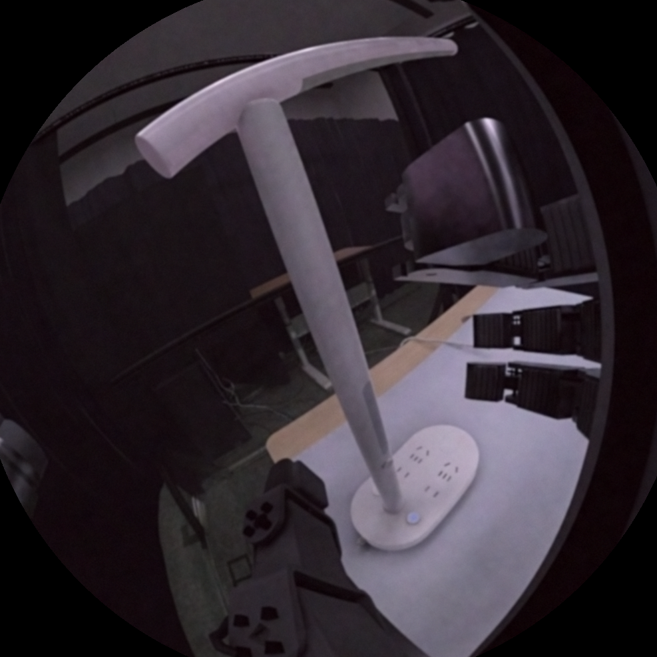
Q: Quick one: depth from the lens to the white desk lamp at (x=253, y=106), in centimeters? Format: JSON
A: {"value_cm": 6.5}
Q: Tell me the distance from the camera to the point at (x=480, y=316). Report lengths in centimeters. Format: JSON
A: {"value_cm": 13.5}
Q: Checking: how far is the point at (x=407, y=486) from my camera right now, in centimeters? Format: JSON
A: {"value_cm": 22.3}
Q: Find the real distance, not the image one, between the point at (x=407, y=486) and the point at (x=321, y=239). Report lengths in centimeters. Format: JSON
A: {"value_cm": 26.4}
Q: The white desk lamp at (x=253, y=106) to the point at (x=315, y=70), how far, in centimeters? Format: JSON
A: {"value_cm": 4.5}
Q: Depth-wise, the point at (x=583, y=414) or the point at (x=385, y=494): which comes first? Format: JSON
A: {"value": "point at (x=583, y=414)"}
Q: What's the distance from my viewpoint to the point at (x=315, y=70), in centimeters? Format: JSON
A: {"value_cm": 7.1}
